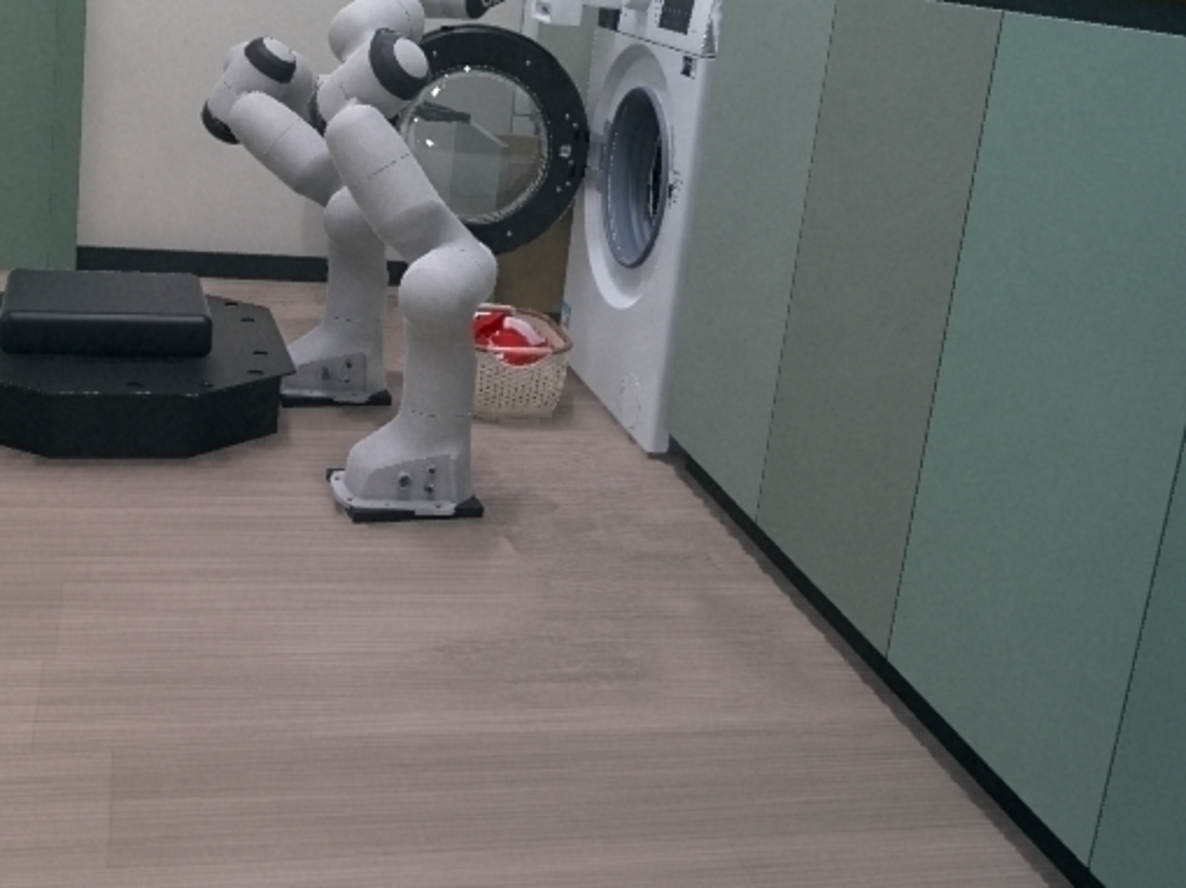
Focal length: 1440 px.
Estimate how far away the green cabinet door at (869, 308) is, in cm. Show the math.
Real span ≈ 76.7 cm
Edges: (822, 593), (921, 0)
Span in pixels = sqrt((921 - 822)^2 + (593 - 0)^2) = 601 px
Depth = focal length * real span / span in pixels = 1440 * 76.7 / 601 = 183.8 cm
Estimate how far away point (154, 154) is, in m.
3.314
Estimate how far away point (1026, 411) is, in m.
1.483
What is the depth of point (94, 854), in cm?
134.0
